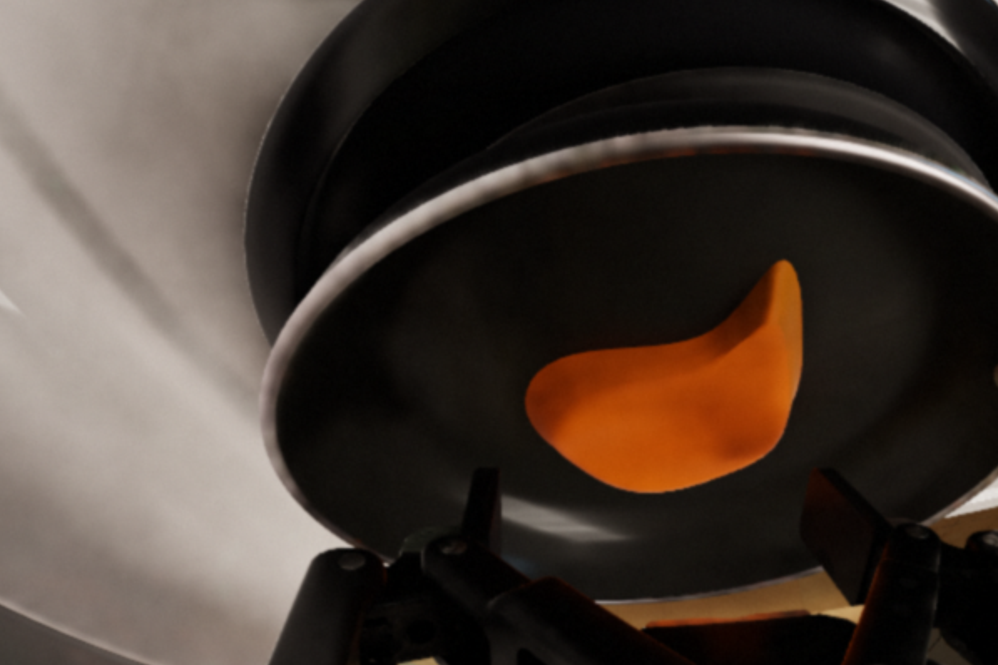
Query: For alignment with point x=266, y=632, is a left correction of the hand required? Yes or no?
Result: yes
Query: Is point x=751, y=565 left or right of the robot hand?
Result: right
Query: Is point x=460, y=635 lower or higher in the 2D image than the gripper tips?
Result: lower
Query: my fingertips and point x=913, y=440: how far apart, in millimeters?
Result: 94
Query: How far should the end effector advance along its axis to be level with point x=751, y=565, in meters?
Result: 0.042
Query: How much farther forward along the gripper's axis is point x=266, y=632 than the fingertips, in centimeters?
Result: 5.1
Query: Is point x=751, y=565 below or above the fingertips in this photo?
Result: below
